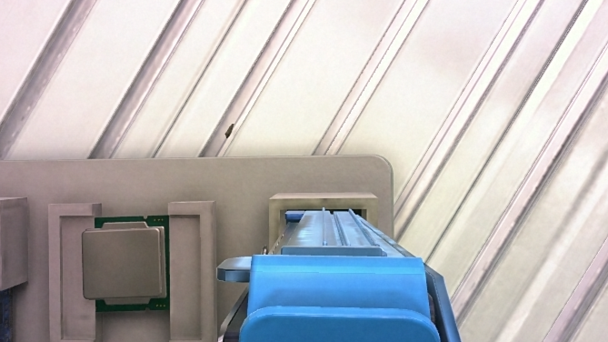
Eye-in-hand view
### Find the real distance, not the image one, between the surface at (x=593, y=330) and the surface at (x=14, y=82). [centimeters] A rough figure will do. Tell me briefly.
Looks like 26 cm.

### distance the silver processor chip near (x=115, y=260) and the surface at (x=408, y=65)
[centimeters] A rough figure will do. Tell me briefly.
I get 14 cm.

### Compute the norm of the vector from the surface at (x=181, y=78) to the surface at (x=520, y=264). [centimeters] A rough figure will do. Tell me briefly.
Straight line: 16 cm.

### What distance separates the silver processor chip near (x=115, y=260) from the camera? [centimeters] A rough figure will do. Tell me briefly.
It's roughly 26 cm from the lens.

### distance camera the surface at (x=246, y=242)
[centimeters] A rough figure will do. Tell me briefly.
The camera is 27 cm from the surface at (x=246, y=242).

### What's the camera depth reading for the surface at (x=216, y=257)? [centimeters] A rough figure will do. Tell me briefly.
Maybe 27 cm.

